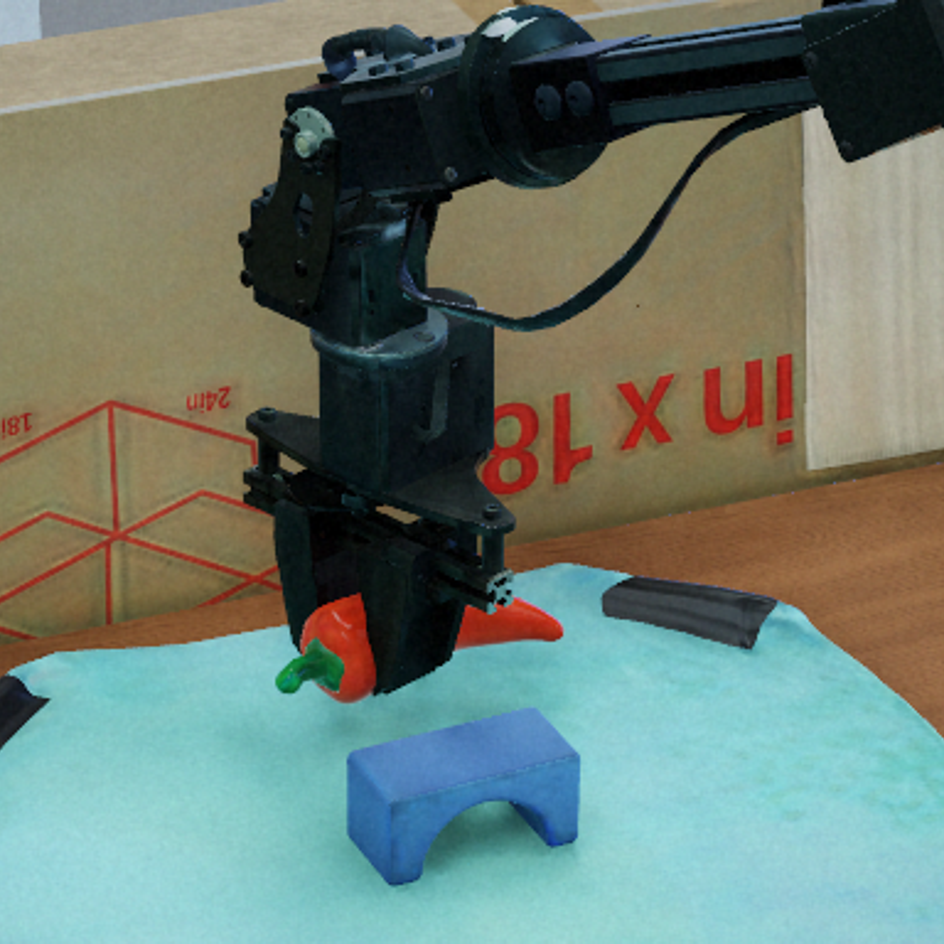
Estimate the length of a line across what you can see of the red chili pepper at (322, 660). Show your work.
Physical span ≈ 2.5 cm
Edges: (313, 612), (329, 697)
Apparent span = sqrt((329 - 313)^2 + (697 - 612)^2) = 86 px
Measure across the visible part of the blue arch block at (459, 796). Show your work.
Physical span ≈ 6.7 cm
Edges: (346, 825), (580, 767)
Apparent span = sqrt((580 - 346)^2 + (825 - 767)^2) = 241 px
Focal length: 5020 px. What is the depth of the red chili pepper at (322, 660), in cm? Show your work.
Depth = focal length * physical span / apparent span = 5020 * 2.5 / 86 = 145.9 cm
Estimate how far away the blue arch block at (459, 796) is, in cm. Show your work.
Depth = focal length * physical span / apparent span = 5020 * 6.7 / 241 = 139.6 cm
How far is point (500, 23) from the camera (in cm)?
130.8
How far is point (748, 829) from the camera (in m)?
1.411
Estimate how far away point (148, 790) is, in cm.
143.6
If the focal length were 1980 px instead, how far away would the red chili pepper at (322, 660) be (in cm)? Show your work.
Depth = focal length * physical span / apparent span = 1980 * 2.5 / 86 = 57.6 cm
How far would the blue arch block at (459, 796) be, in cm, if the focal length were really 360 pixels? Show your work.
Depth = focal length * physical span / apparent span = 360 * 6.7 / 241 = 10.0 cm
